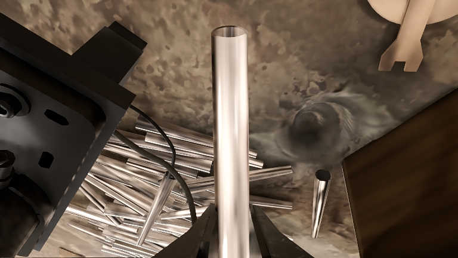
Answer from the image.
Left/right offset of the spanner at [410, 27] with respect to the end effector? I need it in mm.
=> 146 millimetres right
Which way is the steel tube at [319, 189] from the gripper, left or right?
=> right
Suppose you drive the end effector forward by 220 millimetres. Would you still come up short of the steel tube at [319, 189]? Yes or no?
=> no
